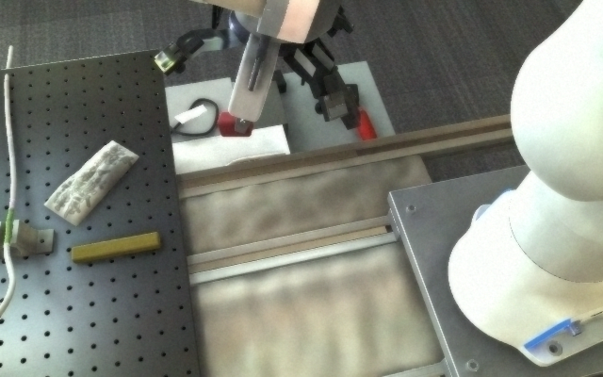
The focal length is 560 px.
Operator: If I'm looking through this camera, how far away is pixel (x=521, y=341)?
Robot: 573 mm
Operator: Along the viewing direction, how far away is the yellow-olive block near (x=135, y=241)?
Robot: 690 mm
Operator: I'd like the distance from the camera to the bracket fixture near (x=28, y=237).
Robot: 683 mm
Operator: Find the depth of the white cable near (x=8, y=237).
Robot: 652 mm
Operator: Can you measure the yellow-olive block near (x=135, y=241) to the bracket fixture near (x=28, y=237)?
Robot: 128 mm
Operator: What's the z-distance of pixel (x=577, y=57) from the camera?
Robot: 288 mm
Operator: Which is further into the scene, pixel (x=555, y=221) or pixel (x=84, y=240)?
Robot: pixel (x=84, y=240)
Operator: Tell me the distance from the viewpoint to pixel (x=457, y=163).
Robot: 1749 mm
